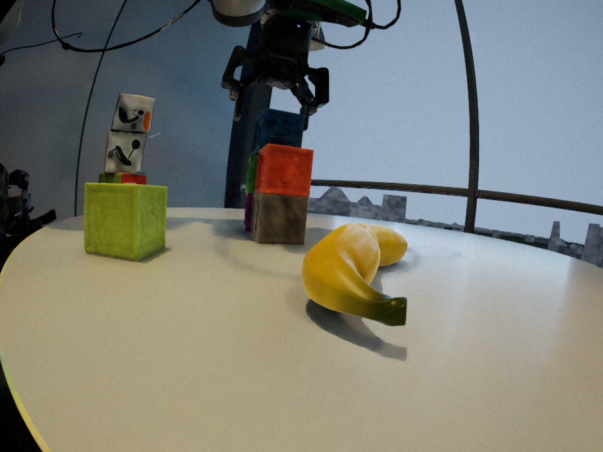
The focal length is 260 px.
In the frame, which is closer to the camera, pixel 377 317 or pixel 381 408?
pixel 381 408

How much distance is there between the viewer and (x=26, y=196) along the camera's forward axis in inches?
12.39

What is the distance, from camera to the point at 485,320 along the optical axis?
10.3 centimetres

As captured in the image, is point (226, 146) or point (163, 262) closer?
point (163, 262)

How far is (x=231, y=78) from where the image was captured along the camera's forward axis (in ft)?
0.93

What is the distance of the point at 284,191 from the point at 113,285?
0.20m

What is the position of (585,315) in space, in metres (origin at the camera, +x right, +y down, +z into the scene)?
(0.181, 0.060, 0.084)

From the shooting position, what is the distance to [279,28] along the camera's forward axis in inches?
10.78

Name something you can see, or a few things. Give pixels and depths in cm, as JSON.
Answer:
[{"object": "lime green block", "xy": [129, 209], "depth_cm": 15.4}, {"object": "yellow banana", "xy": [332, 280], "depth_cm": 9.5}, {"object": "red-orange cube", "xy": [296, 164], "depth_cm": 27.7}, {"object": "gray-brown cube", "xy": [272, 214], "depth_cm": 27.4}, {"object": "patterned toy cube", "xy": [130, 120], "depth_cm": 38.4}]

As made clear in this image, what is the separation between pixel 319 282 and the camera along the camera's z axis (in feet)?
0.32

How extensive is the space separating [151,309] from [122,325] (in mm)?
19

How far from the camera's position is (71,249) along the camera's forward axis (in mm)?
152

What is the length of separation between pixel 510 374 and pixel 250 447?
8.5cm

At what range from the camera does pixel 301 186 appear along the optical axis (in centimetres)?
28.4

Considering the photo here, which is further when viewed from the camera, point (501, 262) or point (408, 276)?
point (501, 262)

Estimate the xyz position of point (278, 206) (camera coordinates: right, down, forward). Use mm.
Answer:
(-24, -21, 276)

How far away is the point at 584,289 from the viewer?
0.13 m

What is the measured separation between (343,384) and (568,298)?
201mm
